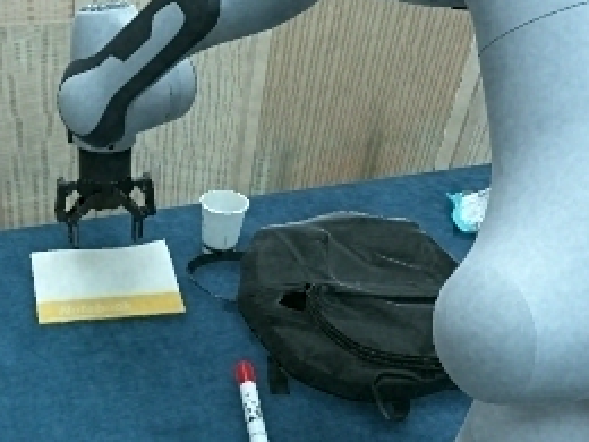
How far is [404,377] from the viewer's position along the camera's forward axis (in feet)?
3.032

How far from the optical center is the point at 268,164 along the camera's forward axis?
1.693 meters

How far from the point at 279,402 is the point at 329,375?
0.232ft

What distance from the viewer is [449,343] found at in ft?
1.630

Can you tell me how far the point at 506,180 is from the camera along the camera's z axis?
1.769 ft

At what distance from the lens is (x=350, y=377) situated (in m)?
0.914

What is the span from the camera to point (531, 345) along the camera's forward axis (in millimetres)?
463

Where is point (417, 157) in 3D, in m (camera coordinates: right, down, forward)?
(0.253, -0.125, 1.699)

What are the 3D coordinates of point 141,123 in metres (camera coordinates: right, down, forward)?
(-0.182, -0.112, 0.865)

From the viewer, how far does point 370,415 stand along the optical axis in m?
0.917

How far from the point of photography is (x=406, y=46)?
5.195 feet

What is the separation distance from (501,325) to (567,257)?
5.8 centimetres
